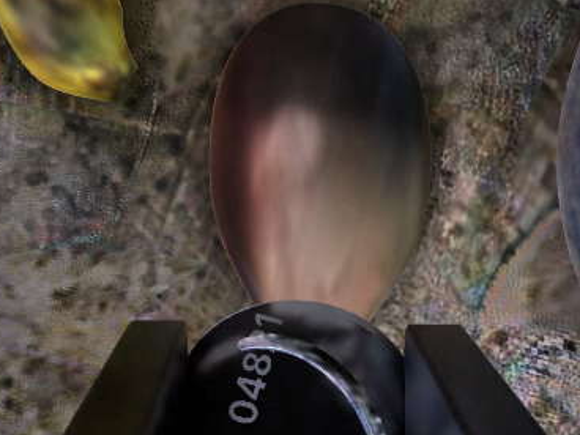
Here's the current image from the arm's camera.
Is point (27, 350) nearer than 0.09 meters to the camera or not?
A. No
B. Yes
-> A
Checking: how far is point (476, 164) from my camera right now?
A. 0.35 meters
B. 0.15 meters
C. 0.23 meters
D. 0.54 meters
-> C
How far is point (52, 40) to point (27, 350)?
A. 0.05 meters
B. 0.09 meters
-> B
